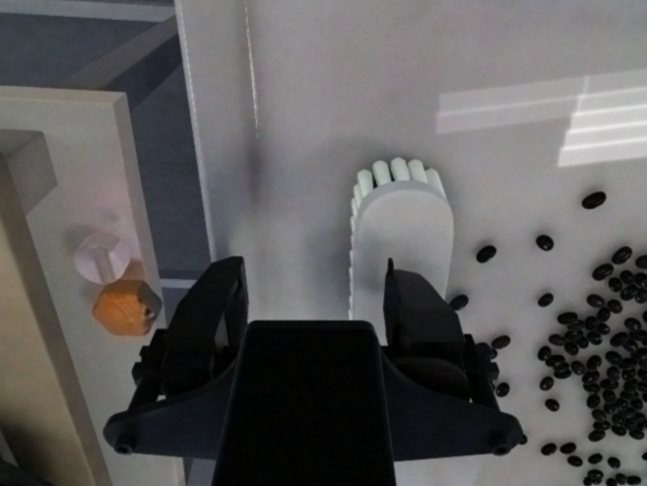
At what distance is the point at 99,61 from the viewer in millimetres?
357

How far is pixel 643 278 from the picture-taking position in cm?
20.8

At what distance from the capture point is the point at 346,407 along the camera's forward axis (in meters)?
0.082

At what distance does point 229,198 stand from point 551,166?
121 millimetres

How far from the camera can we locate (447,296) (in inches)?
8.59

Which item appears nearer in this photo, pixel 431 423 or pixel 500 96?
pixel 431 423

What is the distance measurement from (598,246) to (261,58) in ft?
0.514

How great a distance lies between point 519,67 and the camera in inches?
6.49

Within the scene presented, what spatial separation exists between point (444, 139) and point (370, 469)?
0.134 m

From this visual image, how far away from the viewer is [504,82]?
16.7 centimetres

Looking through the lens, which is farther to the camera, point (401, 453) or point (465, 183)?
point (465, 183)

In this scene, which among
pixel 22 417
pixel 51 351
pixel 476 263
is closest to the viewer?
pixel 476 263

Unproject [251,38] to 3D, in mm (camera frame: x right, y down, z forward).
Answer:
(-23, -66, 159)

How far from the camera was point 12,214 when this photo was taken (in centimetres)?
21.0

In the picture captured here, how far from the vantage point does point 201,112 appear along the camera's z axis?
5.62 inches

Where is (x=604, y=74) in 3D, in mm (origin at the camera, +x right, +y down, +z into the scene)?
(96, -58, 166)

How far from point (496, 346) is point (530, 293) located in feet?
0.101

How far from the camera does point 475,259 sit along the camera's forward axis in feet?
0.681

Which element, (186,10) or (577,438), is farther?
(577,438)

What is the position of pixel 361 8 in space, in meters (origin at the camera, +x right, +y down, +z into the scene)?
(0.012, -0.074, 0.155)

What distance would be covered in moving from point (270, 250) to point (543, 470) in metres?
0.225

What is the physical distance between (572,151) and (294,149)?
104 millimetres

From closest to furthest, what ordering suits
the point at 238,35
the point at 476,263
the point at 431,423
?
the point at 431,423, the point at 238,35, the point at 476,263
